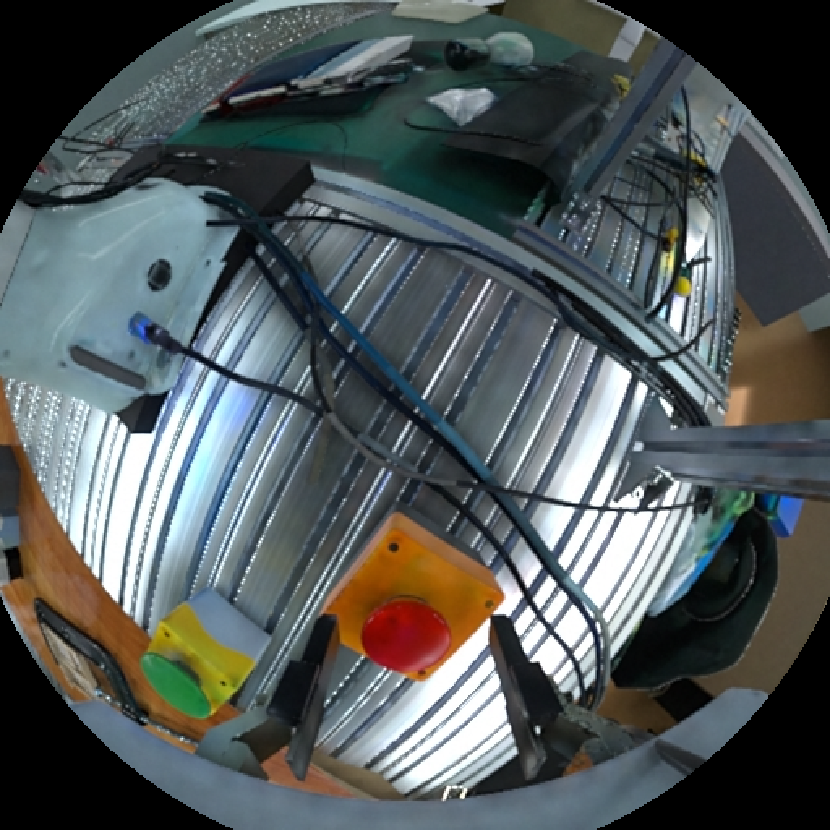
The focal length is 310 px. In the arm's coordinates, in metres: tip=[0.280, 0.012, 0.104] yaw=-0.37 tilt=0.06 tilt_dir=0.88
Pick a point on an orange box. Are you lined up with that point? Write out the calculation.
Orange box: at (414, 595)
Spot straight below the gripper: (412, 621)
Gap right in the image ≈ 0.002 m
Gap up in the image ≈ 0.012 m
Image right, in the arm's axes = (cos(yaw), sin(yaw)) = (cos(-0.37), sin(-0.37)) = (0.932, -0.362)
Image up, in the arm's axes = (-sin(yaw), cos(yaw)) = (0.362, 0.932)
Move = gap right * image right + gap up * image up = 0.002 * (0.932, -0.362) + 0.012 * (0.362, 0.932) = (0.006, 0.010) m
Target = tip + move = (0.280, 0.012) + (0.006, 0.010) = (0.286, 0.022) m
Distance to move = sqrt(0.006^2 + 0.010^2) = 0.012 m
Lined up (within 0.02 m)? 0.012 < 0.02, so yes
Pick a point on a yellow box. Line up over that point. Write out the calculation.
Yellow box: at (192, 660)
Spot straight below the gripper: (412, 621)
Gap right in the image ≈ -0.147 m
Gap up in the image ≈ -0.067 m
Image right, in the arm's axes = (cos(yaw), sin(yaw)) = (cos(-0.37), sin(-0.37)) = (0.932, -0.362)
Image up, in the arm's axes = (-sin(yaw), cos(yaw)) = (0.362, 0.932)
Move = gap right * image right + gap up * image up = -0.147 * (0.932, -0.362) + (-0.067) * (0.362, 0.932) = (-0.161, -0.009) m
Target = tip + move = (0.280, 0.012) + (-0.161, -0.009) = (0.119, 0.003) m
Distance to move = sqrt((-0.161)^2 + (-0.009)^2) = 0.161 m
Lined up already (within 0.02 m)? 0.161 >= 0.02, so no
